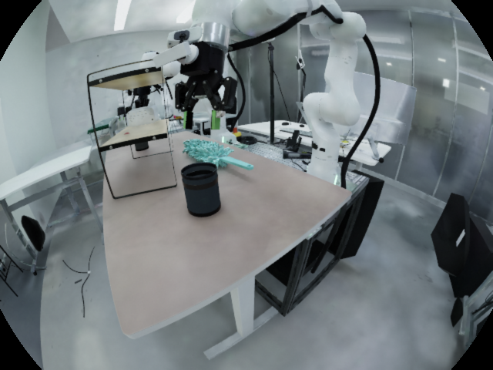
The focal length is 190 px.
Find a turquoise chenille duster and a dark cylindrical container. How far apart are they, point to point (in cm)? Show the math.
Turquoise chenille duster: pixel (217, 158), depth ≈ 62.9 cm
Dark cylindrical container: pixel (193, 174), depth ≈ 43.1 cm
Gap across the image ≈ 7.0 cm
Depth gap = 62.9 - 43.1 = 19.8 cm
Distance = √(gap across the image² + depth gap²) = √(7.0² + 19.8²) = 21.0 cm
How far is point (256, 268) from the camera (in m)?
0.282
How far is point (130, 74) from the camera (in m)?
0.351
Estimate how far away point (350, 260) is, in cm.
124.4
